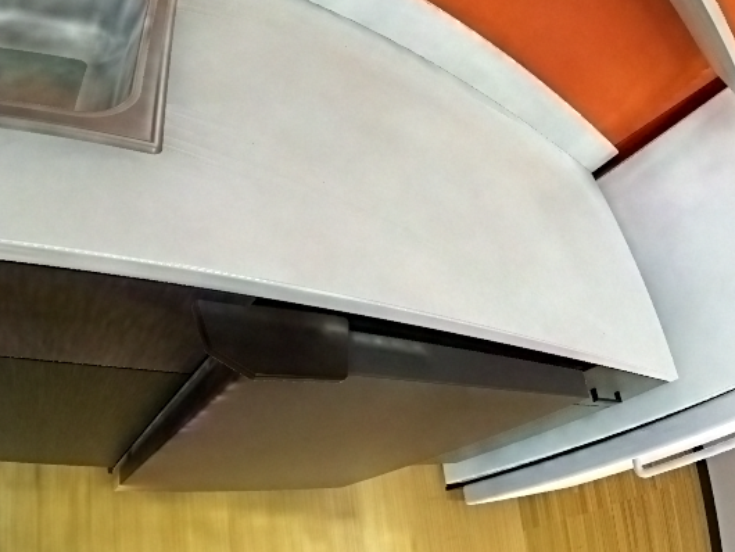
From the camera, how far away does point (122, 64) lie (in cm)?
53.2

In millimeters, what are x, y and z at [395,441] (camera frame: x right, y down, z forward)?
(51, 267, 773)

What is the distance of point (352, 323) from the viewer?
487 mm

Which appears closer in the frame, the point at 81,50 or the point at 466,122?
the point at 81,50

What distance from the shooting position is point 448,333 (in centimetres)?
57.5

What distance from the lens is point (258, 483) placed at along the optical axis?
3.156 ft

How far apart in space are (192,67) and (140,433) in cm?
55.5

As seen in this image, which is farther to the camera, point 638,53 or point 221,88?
point 638,53

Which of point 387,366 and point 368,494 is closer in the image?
point 387,366

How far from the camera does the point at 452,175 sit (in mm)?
688

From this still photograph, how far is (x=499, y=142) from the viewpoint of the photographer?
903mm

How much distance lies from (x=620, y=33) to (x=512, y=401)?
84.0cm

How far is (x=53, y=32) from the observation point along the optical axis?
52.2cm

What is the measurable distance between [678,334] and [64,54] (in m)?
1.328

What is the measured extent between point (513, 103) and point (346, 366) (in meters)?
0.855

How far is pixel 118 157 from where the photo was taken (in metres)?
0.360

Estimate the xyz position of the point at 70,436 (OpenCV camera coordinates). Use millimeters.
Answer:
(-464, 241, 642)

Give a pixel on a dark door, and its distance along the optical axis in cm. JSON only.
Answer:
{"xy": [402, 393], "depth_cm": 53.9}
